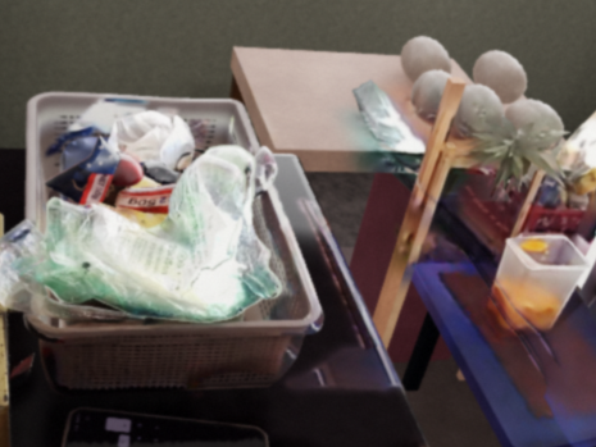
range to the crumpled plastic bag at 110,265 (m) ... 0.640
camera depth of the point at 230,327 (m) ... 0.654
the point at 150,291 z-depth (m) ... 0.647
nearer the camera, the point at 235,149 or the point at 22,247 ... point at 22,247
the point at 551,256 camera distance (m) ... 2.087
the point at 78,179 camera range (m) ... 0.774
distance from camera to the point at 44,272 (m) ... 0.637
